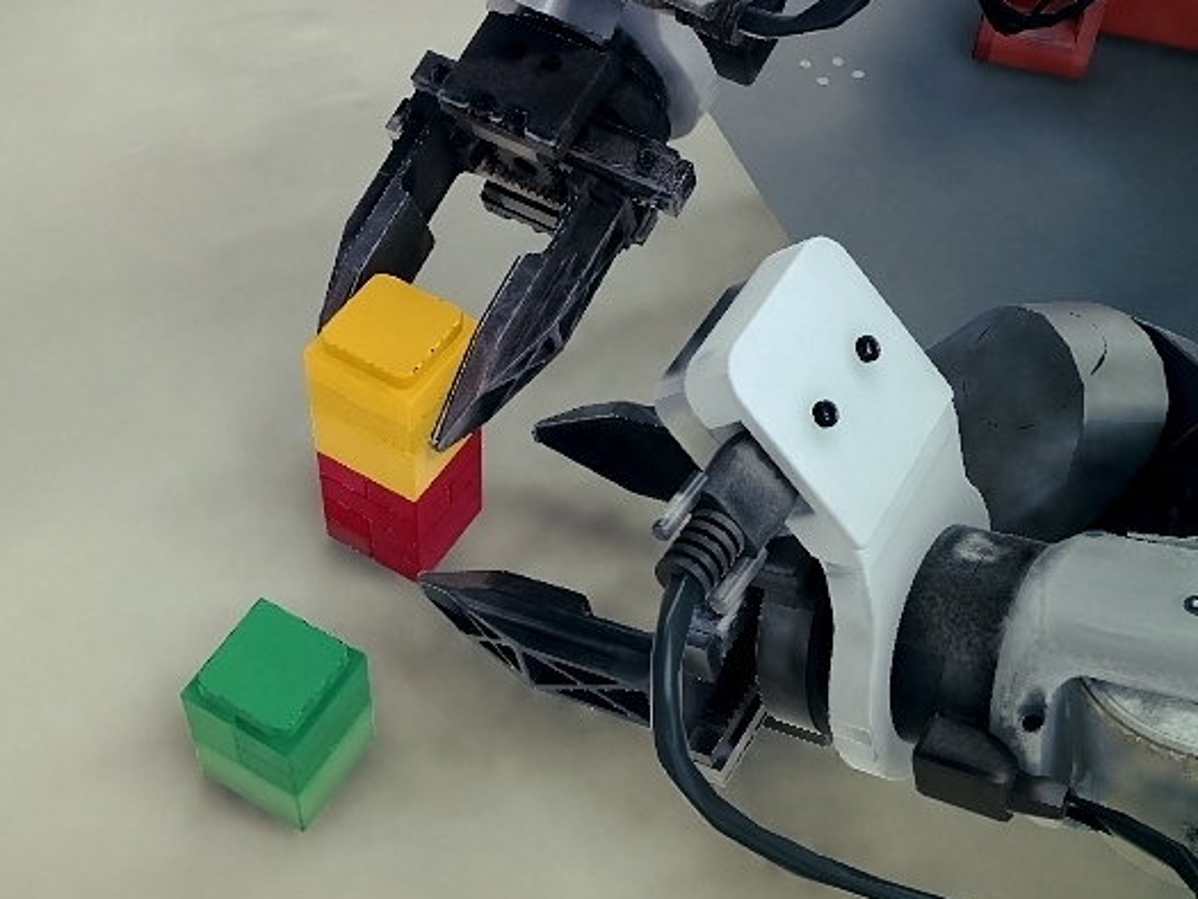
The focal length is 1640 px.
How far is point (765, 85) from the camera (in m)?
1.78
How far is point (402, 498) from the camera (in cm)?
41.7
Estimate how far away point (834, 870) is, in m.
0.29
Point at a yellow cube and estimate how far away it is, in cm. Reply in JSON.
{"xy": [359, 411], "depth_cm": 40.1}
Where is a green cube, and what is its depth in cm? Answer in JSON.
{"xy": [268, 703], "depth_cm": 37.3}
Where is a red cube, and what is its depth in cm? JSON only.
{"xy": [407, 537], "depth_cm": 43.0}
